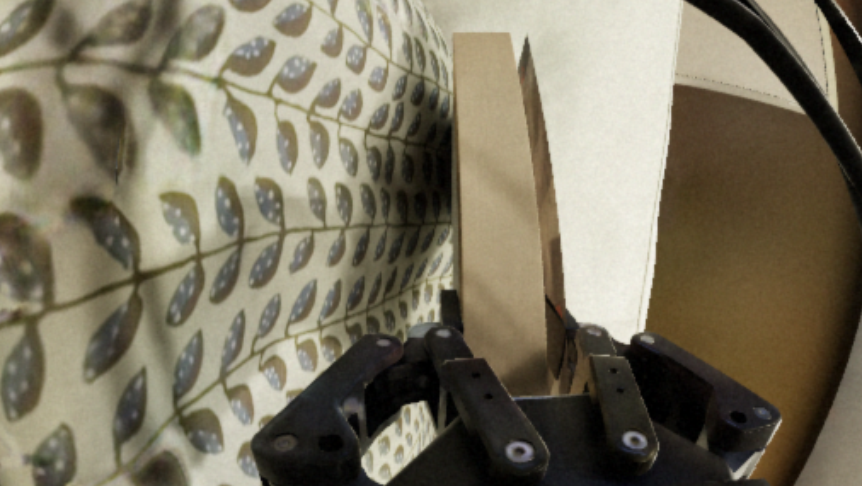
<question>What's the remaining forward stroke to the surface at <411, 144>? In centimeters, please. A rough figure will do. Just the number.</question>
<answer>6</answer>
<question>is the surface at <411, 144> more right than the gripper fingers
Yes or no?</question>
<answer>No.</answer>
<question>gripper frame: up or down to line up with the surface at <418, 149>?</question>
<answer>up</answer>
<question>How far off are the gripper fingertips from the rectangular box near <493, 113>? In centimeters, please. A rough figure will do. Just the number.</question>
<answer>8</answer>
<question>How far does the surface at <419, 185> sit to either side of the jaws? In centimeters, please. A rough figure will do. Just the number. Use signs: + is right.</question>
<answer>-3</answer>
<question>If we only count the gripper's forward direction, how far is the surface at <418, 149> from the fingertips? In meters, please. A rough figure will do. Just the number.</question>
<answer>0.07</answer>
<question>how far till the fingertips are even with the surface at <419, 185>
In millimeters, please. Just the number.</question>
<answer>71</answer>
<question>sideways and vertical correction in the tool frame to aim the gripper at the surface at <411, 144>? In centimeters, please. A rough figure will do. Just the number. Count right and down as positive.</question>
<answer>[-4, -7]</answer>
